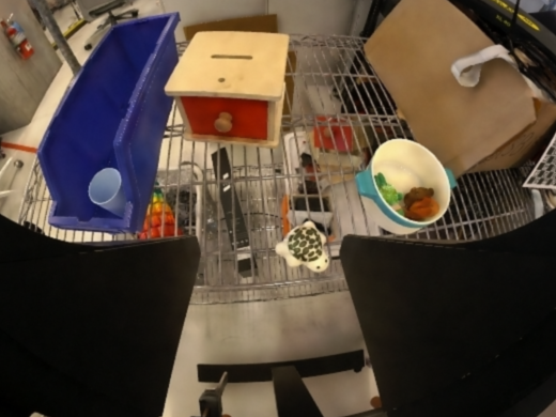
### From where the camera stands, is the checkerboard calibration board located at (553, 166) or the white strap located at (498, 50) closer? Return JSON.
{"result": "white strap"}

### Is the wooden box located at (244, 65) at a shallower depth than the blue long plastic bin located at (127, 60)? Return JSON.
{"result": true}

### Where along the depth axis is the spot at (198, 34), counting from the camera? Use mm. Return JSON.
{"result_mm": 329}

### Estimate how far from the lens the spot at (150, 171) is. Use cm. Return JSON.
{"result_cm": 32.5}

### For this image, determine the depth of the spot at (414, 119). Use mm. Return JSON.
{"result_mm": 407}

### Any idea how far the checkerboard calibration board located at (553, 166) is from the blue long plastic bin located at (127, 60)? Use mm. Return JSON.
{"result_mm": 886}

